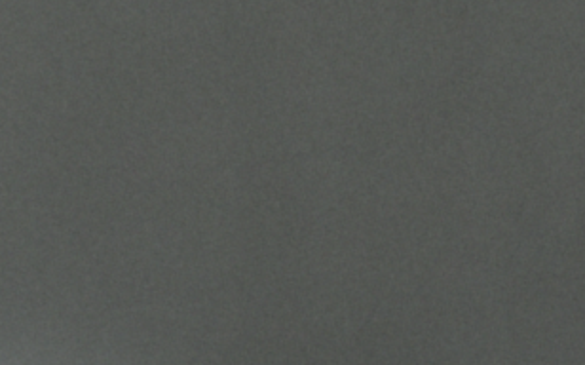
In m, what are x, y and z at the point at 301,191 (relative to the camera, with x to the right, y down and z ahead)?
(0.000, 0.000, 0.075)

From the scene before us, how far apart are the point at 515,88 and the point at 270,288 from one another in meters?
0.018

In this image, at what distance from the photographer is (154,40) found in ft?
0.253

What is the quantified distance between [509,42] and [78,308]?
0.095 ft

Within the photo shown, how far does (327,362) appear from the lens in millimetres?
74

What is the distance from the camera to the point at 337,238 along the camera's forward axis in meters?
0.075

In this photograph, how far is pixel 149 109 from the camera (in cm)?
7.6

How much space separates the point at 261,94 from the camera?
76 millimetres

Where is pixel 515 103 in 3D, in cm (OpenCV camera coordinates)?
(1.3, -0.5, 7.7)

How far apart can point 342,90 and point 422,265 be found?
1.1 centimetres

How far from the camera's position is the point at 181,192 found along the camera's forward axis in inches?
2.97

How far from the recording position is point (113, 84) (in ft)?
0.252

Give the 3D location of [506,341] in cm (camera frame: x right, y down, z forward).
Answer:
(1.2, 0.9, 7.5)

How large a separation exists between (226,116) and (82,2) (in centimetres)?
1.1

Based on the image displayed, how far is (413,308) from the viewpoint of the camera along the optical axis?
7.5 cm

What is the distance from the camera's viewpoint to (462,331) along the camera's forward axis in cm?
7.5

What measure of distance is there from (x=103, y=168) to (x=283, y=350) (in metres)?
0.015
